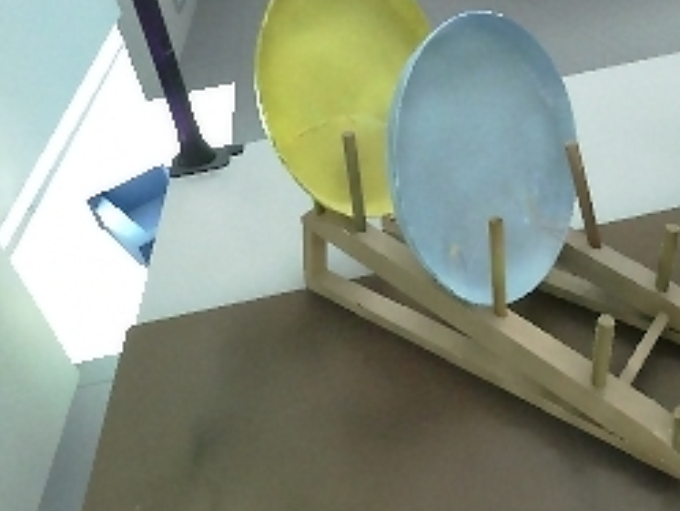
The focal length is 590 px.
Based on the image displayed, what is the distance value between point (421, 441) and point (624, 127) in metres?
0.454

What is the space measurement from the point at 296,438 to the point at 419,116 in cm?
22.1

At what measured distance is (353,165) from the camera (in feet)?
1.262

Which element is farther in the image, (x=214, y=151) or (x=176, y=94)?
(x=214, y=151)

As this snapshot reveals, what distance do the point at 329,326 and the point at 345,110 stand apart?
0.168 meters

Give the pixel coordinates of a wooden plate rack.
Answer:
[645,438]

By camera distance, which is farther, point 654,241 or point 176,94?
point 176,94

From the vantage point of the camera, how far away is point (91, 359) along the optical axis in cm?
163.0

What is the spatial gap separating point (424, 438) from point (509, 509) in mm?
66

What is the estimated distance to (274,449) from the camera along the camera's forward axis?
1.287 ft

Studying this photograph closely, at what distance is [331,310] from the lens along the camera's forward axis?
1.592ft

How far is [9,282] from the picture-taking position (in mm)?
1350

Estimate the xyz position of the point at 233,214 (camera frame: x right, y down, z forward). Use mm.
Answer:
(-112, -46, 633)

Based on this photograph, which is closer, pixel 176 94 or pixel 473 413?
pixel 473 413

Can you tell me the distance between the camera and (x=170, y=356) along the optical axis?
0.478 meters

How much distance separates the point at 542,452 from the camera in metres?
0.354

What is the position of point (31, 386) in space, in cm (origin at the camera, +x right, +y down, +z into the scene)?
(-67.1, 27.9, 136.0)

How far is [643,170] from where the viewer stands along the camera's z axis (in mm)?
562
